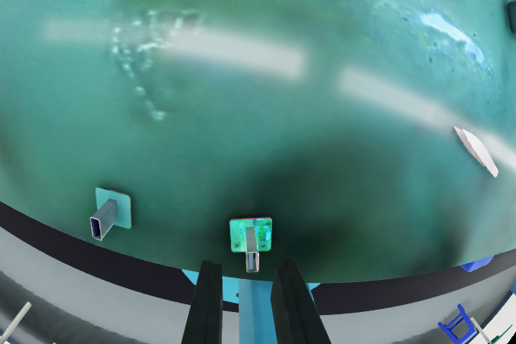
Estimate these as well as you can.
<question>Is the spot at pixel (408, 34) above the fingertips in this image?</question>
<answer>Yes.</answer>
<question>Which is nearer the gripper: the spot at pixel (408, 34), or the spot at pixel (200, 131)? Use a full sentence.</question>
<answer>Of the two candidates, the spot at pixel (408, 34) and the spot at pixel (200, 131), the one nearest the TCP is the spot at pixel (200, 131).</answer>
